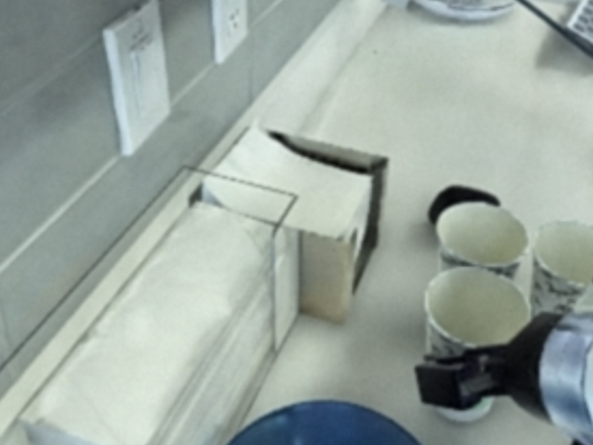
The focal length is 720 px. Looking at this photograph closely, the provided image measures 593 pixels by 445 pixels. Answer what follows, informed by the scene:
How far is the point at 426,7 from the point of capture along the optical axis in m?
1.27

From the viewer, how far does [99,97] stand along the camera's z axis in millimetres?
556

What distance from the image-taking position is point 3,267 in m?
0.51

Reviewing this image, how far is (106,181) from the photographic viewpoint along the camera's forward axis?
60.0 cm

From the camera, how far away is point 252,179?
0.74m

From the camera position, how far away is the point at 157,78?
2.001 ft

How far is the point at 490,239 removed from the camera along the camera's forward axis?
0.72m

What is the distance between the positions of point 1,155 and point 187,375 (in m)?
0.20

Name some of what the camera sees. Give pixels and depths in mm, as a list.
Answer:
- paper cup [475, 243]: 727 mm

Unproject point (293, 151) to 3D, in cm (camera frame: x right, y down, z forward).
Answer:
(-0.2, -8.1, 80.2)

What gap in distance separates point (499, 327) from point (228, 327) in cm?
23.8

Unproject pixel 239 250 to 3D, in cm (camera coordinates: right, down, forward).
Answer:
(-4.7, 2.1, 65.3)

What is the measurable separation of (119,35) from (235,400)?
322 millimetres

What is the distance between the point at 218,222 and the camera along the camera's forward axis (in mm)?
675
